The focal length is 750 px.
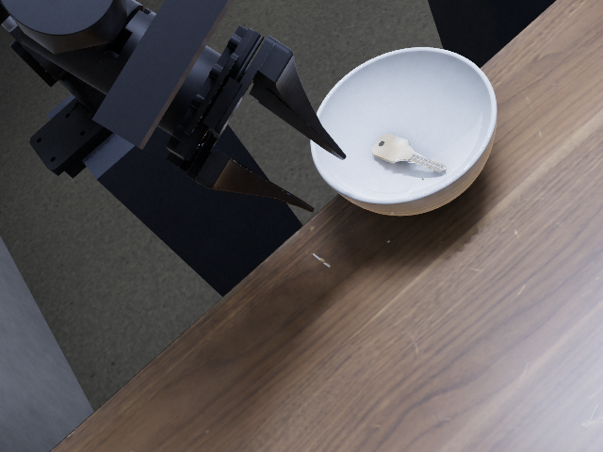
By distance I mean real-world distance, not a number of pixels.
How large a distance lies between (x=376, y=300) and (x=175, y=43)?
0.28m

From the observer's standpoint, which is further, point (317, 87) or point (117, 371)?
point (317, 87)

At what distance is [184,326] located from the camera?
5.621ft

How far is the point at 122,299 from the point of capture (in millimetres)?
1823

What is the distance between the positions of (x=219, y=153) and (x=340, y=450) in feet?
0.76

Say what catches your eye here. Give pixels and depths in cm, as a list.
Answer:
- key [399,146]: 60.0 cm

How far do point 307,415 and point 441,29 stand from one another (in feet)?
2.48

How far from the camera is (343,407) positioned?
0.53 meters

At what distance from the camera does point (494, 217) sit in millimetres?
564

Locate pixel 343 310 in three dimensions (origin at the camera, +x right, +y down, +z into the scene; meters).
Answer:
(0.032, 0.064, 0.572)

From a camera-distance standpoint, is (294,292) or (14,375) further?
(14,375)

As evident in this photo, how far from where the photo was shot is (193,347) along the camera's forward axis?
60.7cm

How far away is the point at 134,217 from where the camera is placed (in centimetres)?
194.7

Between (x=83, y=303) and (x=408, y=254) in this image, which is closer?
(x=408, y=254)

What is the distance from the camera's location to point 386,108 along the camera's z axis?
615mm

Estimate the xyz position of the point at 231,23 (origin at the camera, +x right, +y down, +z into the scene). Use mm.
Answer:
(-205, -593, 2201)

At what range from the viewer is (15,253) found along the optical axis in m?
2.05

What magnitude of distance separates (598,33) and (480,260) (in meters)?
0.22
